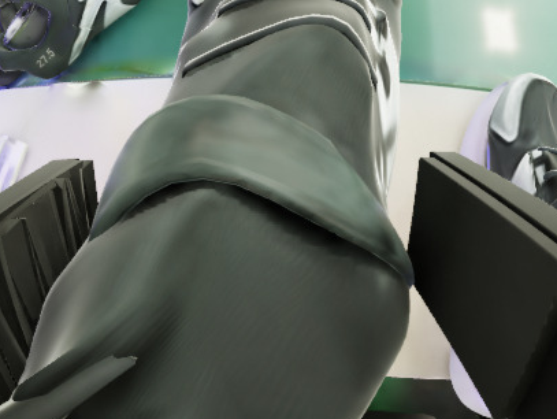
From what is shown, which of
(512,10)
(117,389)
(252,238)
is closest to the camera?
(117,389)

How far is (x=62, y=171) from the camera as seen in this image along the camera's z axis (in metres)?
0.064

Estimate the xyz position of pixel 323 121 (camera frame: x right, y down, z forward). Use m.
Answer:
(0.008, -0.015, 0.066)

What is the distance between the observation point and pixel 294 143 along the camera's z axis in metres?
0.061

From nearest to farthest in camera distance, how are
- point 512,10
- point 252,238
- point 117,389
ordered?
point 117,389, point 252,238, point 512,10

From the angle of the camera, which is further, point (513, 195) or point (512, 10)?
point (512, 10)

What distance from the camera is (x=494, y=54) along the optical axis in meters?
0.337

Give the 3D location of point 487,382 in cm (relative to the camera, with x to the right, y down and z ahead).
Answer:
(3.2, 2.6, 5.0)

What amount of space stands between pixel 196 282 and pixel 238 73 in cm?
3.9

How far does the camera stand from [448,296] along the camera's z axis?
66mm

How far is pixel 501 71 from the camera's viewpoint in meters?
0.334

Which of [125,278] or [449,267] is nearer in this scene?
[125,278]

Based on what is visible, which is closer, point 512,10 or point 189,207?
point 189,207

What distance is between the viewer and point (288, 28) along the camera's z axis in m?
0.065

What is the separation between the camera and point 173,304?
0.125 ft

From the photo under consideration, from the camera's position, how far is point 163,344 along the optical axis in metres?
0.035

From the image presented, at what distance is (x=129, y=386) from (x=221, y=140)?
37 mm

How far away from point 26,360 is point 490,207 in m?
0.070

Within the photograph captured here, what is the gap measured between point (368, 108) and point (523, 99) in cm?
21.9

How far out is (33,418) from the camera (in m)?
0.023

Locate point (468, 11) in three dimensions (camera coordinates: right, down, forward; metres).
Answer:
(0.201, -0.203, 0.347)

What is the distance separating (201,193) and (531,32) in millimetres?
437

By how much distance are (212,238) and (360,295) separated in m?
0.024
